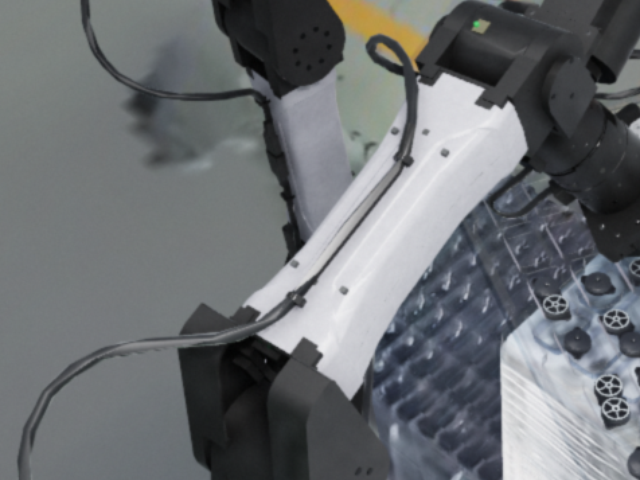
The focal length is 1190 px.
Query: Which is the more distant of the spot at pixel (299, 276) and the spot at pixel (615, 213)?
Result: spot at pixel (615, 213)
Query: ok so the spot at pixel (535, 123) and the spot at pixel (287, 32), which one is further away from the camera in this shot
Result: spot at pixel (287, 32)
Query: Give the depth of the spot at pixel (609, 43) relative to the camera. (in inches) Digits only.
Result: 28.1
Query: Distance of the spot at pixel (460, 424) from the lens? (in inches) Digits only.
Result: 57.3
